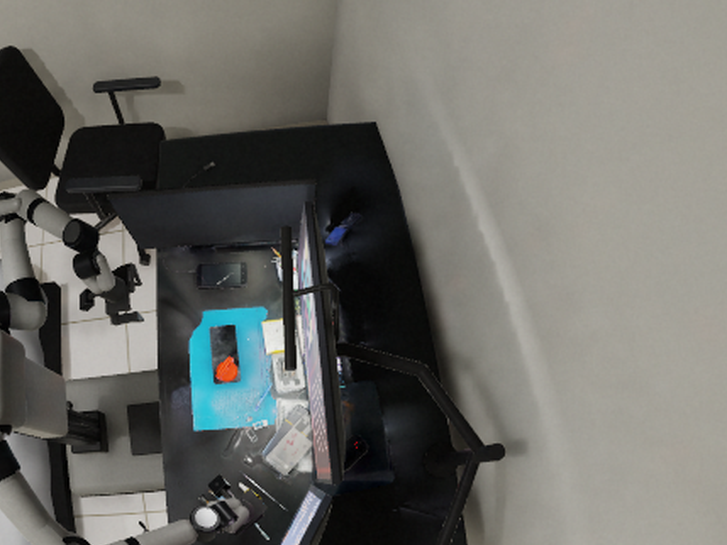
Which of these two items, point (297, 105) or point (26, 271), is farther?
point (297, 105)

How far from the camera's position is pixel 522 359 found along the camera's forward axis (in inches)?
39.96

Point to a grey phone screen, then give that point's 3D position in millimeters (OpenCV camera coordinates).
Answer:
[280, 456], at (-206, 475, 1236)

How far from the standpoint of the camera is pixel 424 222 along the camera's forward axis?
1.455m

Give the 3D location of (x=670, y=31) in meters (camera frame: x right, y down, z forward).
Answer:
(0.366, -0.272, 0.472)

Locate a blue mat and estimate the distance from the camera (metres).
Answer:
[226,400], 1.291 metres

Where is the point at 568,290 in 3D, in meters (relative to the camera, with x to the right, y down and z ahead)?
(0.349, 0.032, 0.815)

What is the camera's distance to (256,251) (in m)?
1.472

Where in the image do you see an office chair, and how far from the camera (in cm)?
[104, 153], 188.1 cm

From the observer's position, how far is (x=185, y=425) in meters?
1.249

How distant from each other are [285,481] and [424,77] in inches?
43.21

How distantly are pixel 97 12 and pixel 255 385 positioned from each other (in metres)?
1.469

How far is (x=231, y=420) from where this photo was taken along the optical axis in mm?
1271

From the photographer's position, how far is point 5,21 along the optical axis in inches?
54.57

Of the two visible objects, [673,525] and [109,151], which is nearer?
[673,525]

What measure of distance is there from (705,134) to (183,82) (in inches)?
81.12

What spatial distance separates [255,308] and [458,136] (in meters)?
0.724

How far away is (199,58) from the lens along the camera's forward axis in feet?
6.305

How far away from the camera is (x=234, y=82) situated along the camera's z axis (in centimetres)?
211.6

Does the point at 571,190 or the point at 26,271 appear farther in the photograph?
the point at 26,271

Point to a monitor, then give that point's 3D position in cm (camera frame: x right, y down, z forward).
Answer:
(312, 528), at (-8.1, 45.9, 82.4)
